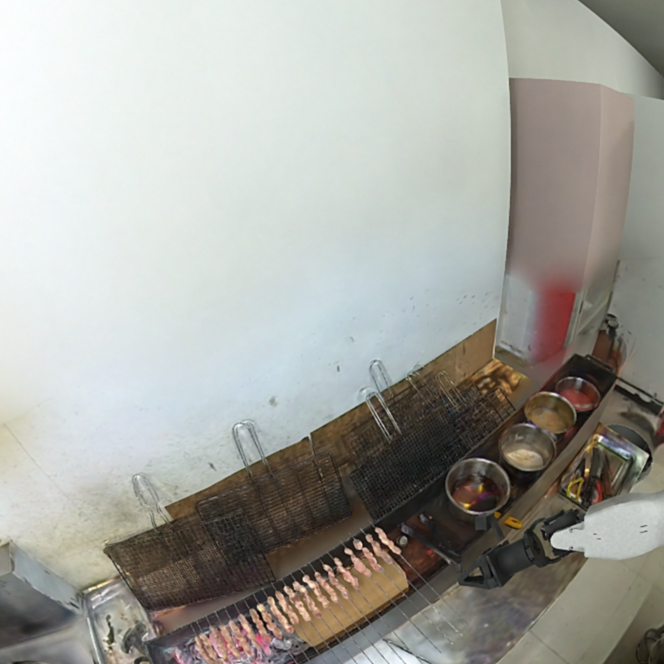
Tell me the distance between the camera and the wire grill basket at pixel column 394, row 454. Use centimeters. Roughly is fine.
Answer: Roughly 104cm
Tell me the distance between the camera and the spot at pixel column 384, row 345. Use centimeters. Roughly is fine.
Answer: Roughly 107cm
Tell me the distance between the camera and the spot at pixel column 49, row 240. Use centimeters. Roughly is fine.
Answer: Roughly 48cm
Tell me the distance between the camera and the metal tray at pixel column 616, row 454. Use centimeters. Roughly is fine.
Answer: Roughly 100cm
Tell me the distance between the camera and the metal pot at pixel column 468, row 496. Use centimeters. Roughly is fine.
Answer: Roughly 83cm
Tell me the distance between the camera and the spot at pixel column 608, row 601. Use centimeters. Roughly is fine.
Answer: Roughly 109cm
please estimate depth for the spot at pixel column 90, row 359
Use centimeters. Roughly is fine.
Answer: Roughly 61cm
